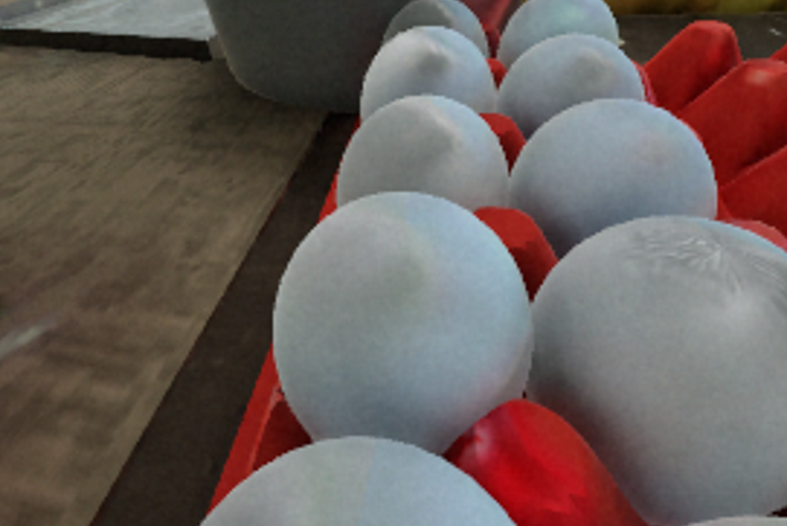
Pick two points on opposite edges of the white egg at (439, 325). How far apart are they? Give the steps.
Physical size ≈ 3.9 cm
Opposite edges: (275, 306), (534, 336)
Size in pixels = √((534 − 275)² + (336 − 306)²) = 261 px
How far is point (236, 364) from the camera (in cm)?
12.7
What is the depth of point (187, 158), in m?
0.214
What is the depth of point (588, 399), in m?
0.065
